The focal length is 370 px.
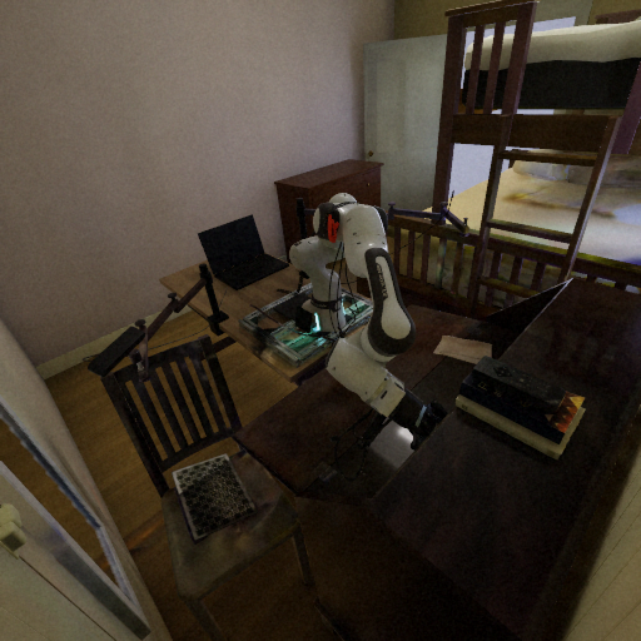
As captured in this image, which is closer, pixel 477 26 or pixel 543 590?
pixel 543 590

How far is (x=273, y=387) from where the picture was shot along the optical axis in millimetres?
2413

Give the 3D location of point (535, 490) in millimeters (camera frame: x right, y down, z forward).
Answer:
(360, 284, 621)

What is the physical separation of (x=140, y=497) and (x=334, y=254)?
5.080ft

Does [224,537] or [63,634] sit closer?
[63,634]

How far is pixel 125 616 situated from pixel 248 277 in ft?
4.92

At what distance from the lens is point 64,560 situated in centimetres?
67.2

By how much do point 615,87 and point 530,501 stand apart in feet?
4.92

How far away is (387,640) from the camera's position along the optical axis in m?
0.89

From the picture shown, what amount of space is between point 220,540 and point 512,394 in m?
0.99

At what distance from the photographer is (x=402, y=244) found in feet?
7.49

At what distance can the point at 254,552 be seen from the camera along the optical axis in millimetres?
1141

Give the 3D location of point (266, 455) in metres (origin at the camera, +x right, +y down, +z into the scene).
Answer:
(-0.156, 0.385, 1.058)

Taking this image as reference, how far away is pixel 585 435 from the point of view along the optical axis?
2.292 ft

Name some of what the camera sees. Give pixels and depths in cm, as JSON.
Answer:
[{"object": "thick dark book", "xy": [480, 393], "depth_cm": 74.2}, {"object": "laptop", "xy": [243, 239], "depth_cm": 217.7}, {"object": "chair", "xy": [190, 566], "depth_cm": 111.8}, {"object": "beige folded paper", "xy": [475, 347], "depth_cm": 130.8}]

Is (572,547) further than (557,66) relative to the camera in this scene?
No

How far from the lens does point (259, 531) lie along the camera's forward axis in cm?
118.7

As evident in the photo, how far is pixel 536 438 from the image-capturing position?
679 mm
